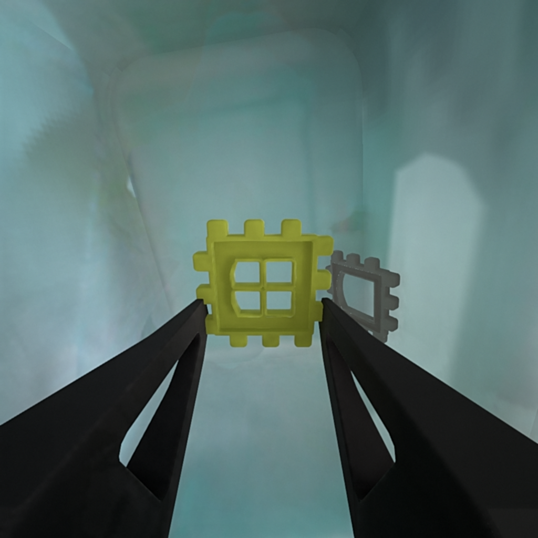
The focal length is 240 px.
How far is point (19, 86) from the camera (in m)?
0.10
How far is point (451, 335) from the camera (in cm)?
9.7
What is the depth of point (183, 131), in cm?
15.1
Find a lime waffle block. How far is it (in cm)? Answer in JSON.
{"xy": [288, 242], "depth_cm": 9.5}
